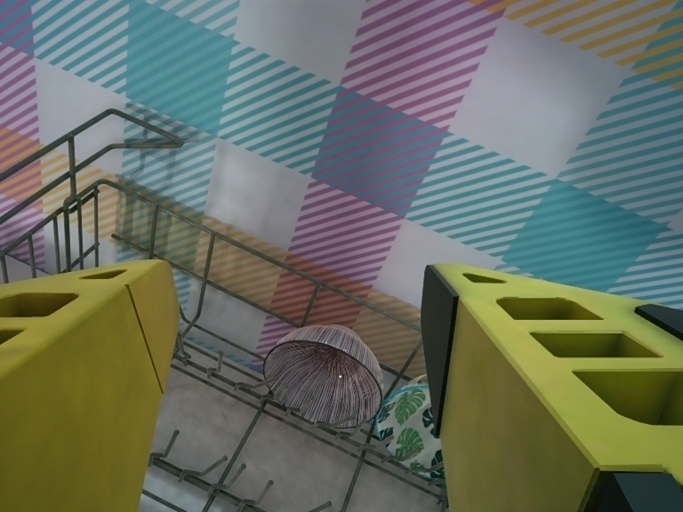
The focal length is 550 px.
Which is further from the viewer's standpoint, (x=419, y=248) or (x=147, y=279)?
(x=419, y=248)

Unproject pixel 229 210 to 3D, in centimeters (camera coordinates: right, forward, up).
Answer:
(-10.4, 51.8, 4.3)

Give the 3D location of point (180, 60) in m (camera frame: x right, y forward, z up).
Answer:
(-0.128, 0.441, 0.155)

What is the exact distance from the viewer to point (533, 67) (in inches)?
14.47

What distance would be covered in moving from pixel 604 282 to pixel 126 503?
44.3 centimetres

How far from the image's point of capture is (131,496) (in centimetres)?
8.0

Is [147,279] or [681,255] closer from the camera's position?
[147,279]

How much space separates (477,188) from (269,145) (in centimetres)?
17.3

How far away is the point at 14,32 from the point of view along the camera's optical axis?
0.471m

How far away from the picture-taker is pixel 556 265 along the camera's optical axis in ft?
1.486

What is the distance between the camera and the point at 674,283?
1.410ft

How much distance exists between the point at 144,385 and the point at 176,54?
0.409 metres

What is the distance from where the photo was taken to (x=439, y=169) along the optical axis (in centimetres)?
43.3

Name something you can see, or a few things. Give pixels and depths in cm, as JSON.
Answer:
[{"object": "wire dish rack", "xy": [227, 498], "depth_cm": 46.6}]

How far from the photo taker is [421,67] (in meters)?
0.389

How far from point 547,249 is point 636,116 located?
0.400 ft

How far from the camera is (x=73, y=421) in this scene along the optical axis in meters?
0.063

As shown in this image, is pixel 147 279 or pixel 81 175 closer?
pixel 147 279
